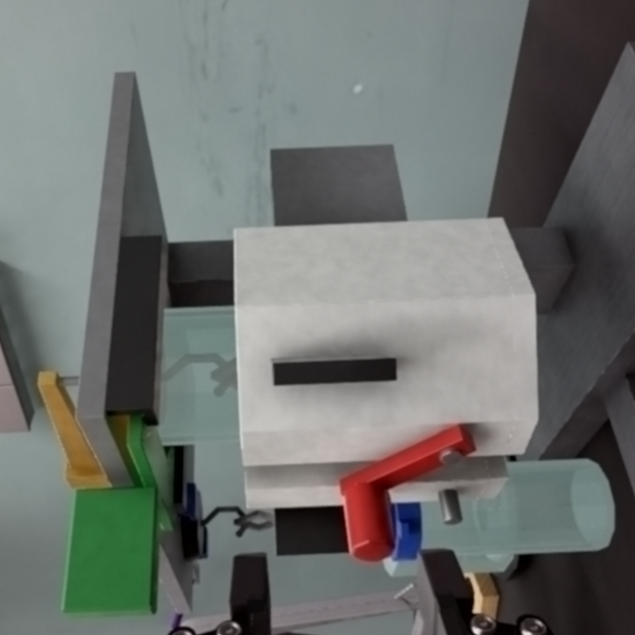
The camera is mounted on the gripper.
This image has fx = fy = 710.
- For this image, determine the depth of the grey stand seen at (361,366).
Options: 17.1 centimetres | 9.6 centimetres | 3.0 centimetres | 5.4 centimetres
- 17.1 centimetres
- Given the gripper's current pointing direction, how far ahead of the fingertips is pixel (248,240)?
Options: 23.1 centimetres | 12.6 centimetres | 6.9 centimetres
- 6.9 centimetres
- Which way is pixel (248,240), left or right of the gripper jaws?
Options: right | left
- left
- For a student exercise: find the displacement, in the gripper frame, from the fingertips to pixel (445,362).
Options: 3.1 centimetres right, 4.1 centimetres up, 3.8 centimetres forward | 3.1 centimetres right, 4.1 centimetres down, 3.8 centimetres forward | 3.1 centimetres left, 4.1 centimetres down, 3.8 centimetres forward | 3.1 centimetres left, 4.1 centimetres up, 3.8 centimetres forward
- 3.1 centimetres right, 4.1 centimetres up, 3.8 centimetres forward
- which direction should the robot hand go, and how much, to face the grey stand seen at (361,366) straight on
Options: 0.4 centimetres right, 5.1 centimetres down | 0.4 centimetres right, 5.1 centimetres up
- 0.4 centimetres right, 5.1 centimetres up
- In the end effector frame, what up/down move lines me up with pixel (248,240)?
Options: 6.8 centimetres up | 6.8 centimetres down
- 6.8 centimetres up
